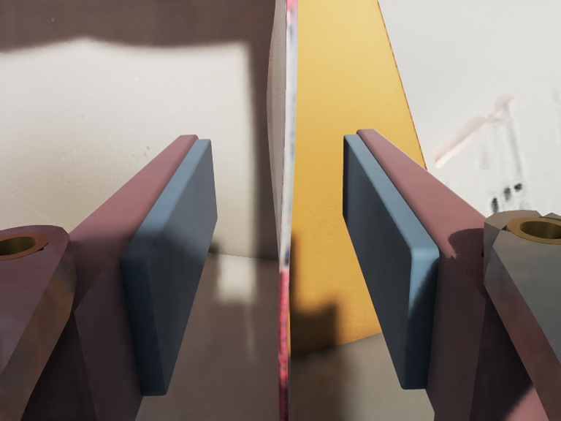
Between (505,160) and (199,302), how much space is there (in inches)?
6.41

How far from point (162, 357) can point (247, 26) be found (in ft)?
0.721

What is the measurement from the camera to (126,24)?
271 millimetres

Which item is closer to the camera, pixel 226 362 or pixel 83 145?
pixel 226 362

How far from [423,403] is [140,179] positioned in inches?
6.32

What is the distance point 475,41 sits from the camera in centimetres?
21.9

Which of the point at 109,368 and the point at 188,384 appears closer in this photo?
the point at 109,368

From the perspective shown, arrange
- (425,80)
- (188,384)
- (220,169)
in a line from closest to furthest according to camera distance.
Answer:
1. (188,384)
2. (425,80)
3. (220,169)

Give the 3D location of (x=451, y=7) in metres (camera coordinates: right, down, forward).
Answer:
(0.076, -0.090, 0.219)

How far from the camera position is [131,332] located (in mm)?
58

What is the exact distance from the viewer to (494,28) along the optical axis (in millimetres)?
215

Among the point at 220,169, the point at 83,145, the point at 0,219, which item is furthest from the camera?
the point at 0,219

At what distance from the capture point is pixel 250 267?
0.275 m

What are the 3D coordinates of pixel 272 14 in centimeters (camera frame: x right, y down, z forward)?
(-0.4, -9.7, 24.4)

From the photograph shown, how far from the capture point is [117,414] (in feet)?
0.172

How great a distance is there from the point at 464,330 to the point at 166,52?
0.254 m

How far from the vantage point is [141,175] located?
81 millimetres

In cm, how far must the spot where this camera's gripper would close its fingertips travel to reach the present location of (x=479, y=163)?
15.3

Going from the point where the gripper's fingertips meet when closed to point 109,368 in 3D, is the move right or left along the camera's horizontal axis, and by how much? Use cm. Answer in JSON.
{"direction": "left", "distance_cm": 1.7}

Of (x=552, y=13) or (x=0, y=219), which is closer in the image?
(x=552, y=13)

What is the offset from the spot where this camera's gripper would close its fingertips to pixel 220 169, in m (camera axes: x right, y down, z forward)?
(-0.033, -0.016, 0.164)

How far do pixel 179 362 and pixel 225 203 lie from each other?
9.8 centimetres

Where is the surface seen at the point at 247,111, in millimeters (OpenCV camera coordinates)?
(-18, -53, 262)

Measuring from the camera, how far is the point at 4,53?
0.303 metres

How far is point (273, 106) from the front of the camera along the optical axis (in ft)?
0.591

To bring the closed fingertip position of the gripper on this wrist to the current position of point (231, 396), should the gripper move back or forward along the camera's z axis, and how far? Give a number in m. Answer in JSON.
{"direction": "forward", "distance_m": 0.081}

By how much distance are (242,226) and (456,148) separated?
0.121m
